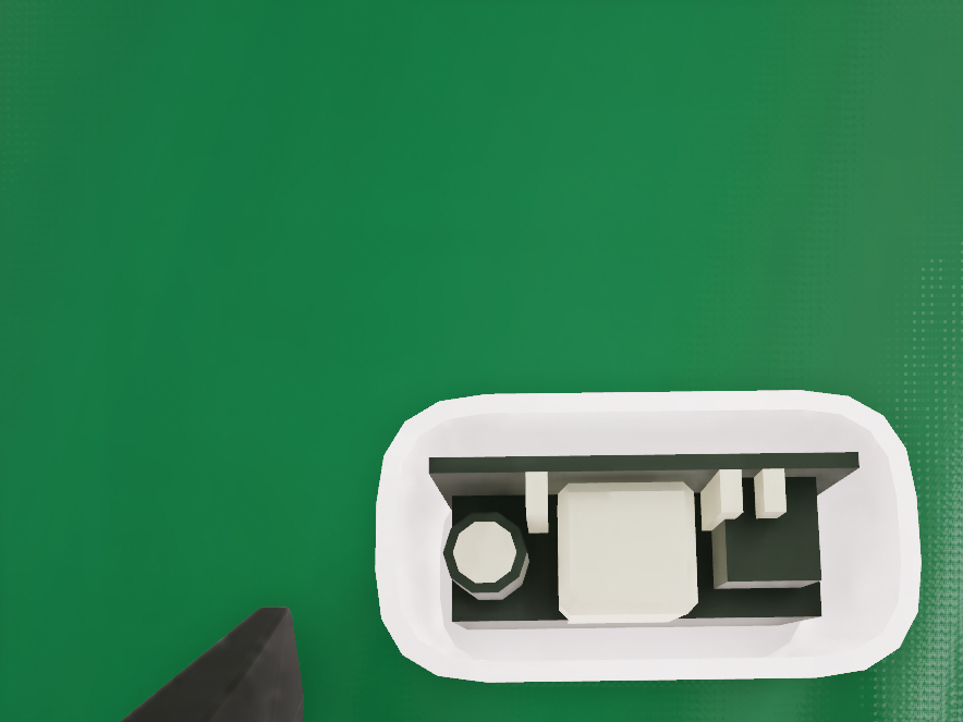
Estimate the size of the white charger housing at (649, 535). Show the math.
Actual span: about 4.9 cm
Endpoints: (375, 539), (919, 532)
Span in pixels = sqrt((919 - 375)^2 + (539 - 532)^2) = 544 px
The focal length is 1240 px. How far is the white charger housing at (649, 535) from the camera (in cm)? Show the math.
Depth = focal length * actual span / span in pixels = 1240 * 4.9 / 544 = 11.2 cm
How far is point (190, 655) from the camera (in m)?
0.155
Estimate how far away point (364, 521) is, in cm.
15.8
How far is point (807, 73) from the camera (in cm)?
17.0
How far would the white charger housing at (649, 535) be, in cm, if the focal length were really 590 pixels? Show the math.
Depth = focal length * actual span / span in pixels = 590 * 4.9 / 544 = 5.3 cm
